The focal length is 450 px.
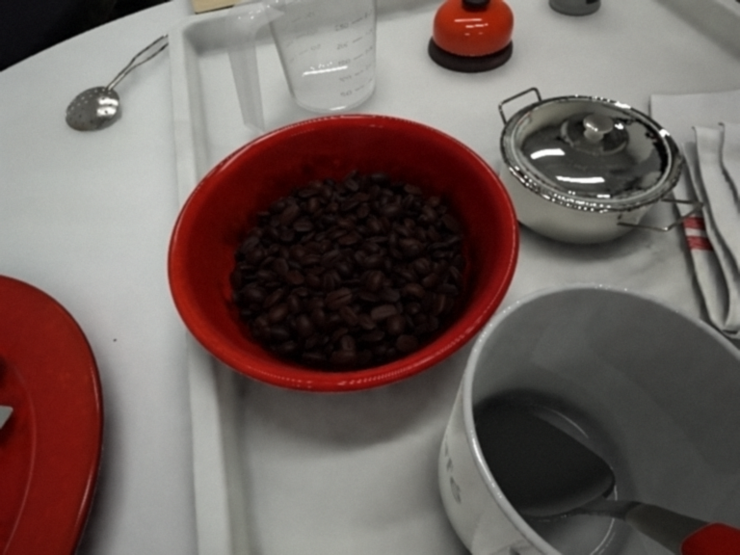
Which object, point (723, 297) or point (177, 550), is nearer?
point (177, 550)

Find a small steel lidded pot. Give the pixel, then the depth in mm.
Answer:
(536, 213), 253 mm

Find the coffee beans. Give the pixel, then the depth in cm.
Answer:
(308, 283), 21.9 cm

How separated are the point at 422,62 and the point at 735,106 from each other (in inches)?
9.00

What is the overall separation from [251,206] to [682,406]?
21.7 cm

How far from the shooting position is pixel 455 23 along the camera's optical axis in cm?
34.5

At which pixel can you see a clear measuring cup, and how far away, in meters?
(335, 42), 0.295 meters

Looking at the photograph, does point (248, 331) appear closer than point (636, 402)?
No

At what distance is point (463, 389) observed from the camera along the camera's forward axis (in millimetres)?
120

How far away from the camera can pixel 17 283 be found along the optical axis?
0.812 ft

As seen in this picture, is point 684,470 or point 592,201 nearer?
point 684,470

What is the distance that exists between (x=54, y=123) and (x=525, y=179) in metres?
0.377

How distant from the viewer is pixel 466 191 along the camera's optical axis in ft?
0.766

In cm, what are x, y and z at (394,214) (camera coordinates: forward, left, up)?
(24.2, -1.3, 3.4)

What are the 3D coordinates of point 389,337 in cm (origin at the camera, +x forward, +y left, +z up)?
(20.5, -0.9, -2.8)

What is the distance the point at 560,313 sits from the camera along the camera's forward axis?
0.486ft

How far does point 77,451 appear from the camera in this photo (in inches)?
7.64

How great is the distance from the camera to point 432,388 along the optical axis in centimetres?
21.9

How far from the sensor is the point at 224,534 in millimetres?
168

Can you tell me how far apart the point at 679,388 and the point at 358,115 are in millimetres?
199
